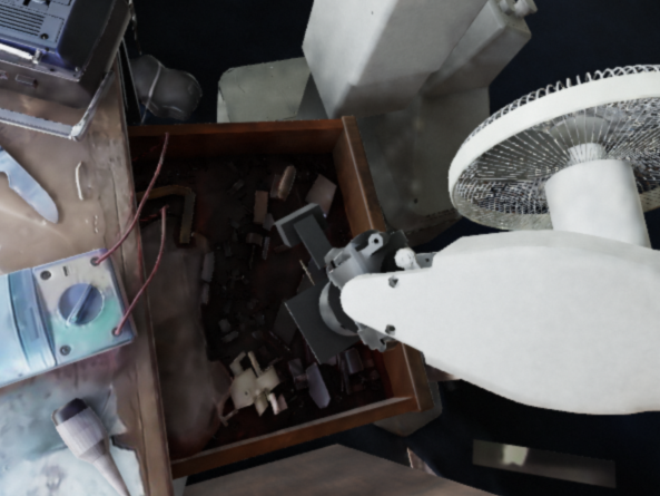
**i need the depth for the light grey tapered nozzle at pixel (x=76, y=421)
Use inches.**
16.8 inches

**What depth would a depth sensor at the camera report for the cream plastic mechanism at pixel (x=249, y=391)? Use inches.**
22.6 inches

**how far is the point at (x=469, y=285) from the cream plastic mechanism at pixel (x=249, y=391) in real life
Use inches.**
14.6 inches

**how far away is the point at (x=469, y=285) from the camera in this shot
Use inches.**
11.0 inches

